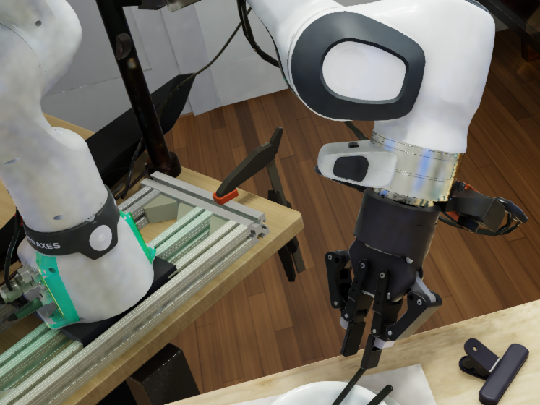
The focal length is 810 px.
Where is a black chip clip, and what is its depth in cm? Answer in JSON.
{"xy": [495, 369], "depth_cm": 84.6}
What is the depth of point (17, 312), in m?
1.071
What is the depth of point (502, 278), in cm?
229.1
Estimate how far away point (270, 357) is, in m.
2.245
